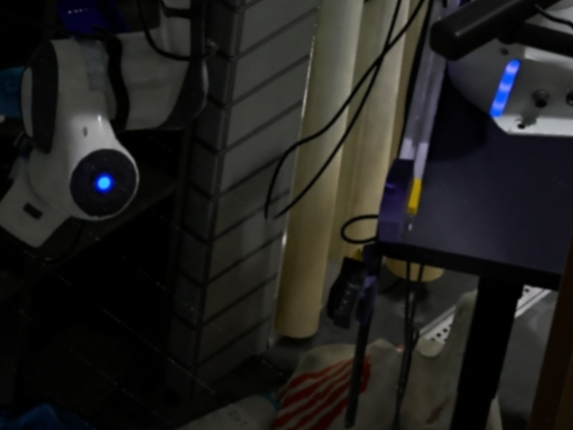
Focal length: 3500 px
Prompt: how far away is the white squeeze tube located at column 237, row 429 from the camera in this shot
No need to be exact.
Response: roughly 4.4 metres

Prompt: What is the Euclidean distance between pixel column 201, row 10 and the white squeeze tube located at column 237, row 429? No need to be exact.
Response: roughly 1.1 metres

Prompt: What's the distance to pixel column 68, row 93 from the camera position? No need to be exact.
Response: roughly 3.4 metres

